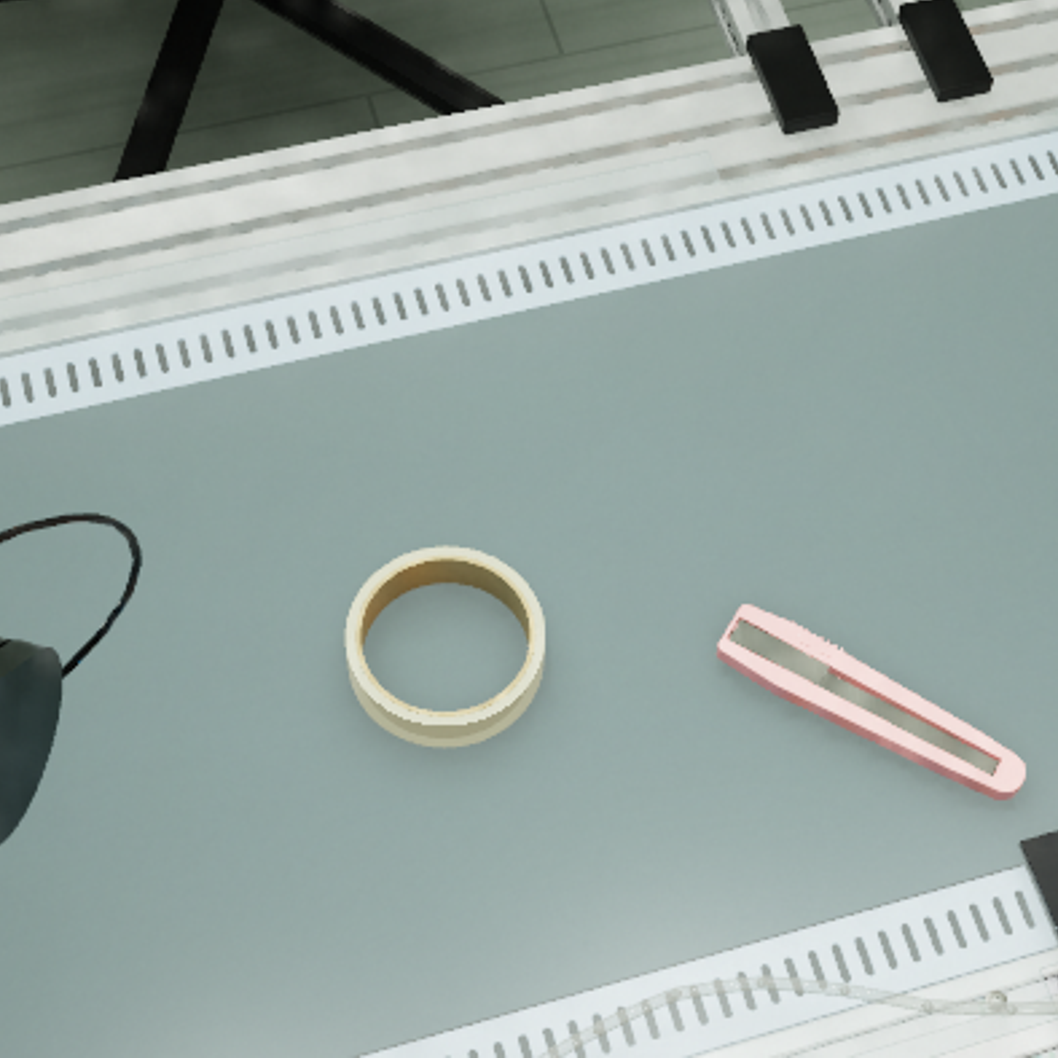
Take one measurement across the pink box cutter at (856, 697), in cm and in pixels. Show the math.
Physical span: about 15.1 cm
Edge pixels: (728, 628), (1020, 785)
Apparent span = sqrt((1020 - 728)^2 + (785 - 628)^2) = 332 px
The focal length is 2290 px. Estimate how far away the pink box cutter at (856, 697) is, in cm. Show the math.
Depth = focal length * physical span / apparent span = 2290 * 15.1 / 332 = 104.2 cm
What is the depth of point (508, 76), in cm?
220.9
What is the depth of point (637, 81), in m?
1.246
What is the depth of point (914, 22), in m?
1.266
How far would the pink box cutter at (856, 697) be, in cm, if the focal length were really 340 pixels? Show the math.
Depth = focal length * physical span / apparent span = 340 * 15.1 / 332 = 15.5 cm
